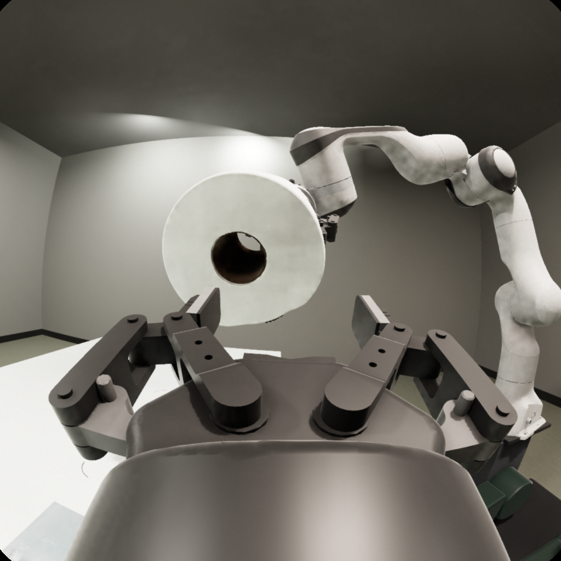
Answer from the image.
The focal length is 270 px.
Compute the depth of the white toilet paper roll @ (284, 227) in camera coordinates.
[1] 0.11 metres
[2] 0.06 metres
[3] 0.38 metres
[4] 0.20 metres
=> 4
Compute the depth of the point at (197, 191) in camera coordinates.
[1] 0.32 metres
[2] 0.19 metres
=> 2
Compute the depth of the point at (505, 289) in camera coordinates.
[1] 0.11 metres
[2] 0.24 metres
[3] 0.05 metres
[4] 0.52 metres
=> 4
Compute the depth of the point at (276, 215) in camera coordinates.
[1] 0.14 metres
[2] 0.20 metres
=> 2
